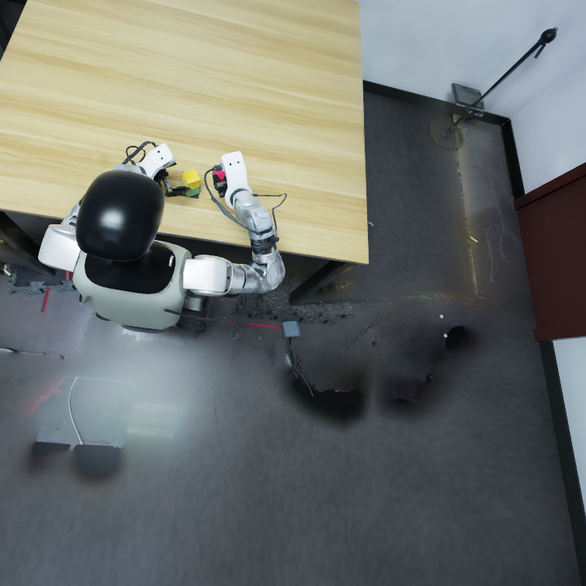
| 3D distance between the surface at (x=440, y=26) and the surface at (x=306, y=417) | 2.22 m |
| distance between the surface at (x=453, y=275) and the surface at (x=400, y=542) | 1.38 m |
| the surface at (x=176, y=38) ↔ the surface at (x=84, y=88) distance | 0.38 m |
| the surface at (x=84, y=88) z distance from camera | 0.98 m |
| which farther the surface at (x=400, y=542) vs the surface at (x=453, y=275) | The surface at (x=453, y=275) |
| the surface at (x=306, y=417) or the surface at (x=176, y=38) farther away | The surface at (x=306, y=417) |
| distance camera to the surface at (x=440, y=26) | 1.92 m |
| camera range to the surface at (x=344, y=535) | 1.70 m |
